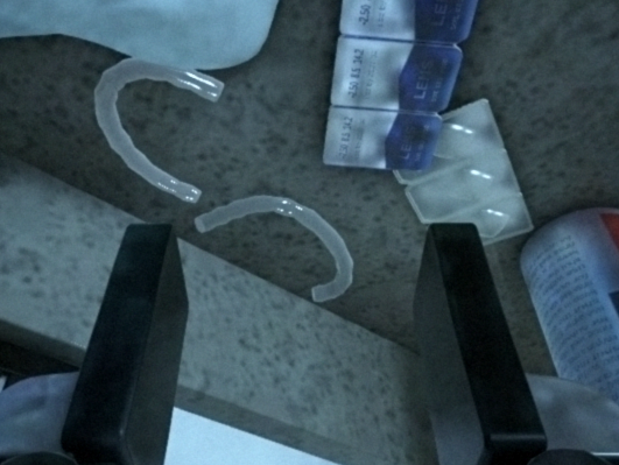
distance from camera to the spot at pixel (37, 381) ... 0.07 metres.
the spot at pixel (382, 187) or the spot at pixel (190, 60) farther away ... The spot at pixel (382, 187).
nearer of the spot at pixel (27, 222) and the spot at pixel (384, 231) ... The spot at pixel (27, 222).
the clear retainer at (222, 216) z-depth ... 0.28 metres.
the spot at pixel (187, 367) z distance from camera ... 0.25 metres.
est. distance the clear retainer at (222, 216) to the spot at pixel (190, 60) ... 0.09 metres.
